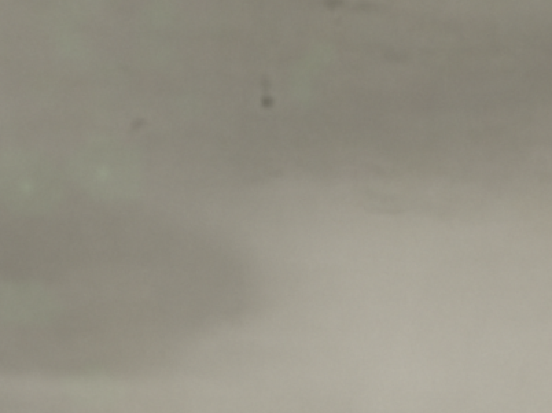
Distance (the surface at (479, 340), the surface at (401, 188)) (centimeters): 4.5
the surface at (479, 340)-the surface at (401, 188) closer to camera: surface at (401, 188)
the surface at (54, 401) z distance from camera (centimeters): 16.7
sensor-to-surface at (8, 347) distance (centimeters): 15.7
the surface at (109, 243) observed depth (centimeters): 14.0
